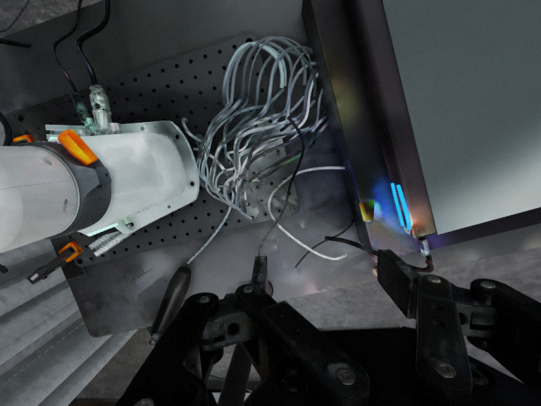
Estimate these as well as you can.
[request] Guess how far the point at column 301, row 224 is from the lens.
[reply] 48.8 cm
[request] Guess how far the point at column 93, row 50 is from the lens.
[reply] 45.6 cm
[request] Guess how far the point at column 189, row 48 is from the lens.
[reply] 44.5 cm
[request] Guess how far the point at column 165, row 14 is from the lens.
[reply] 43.8 cm
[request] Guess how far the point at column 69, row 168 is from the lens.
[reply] 30.9 cm
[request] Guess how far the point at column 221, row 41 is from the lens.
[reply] 44.0 cm
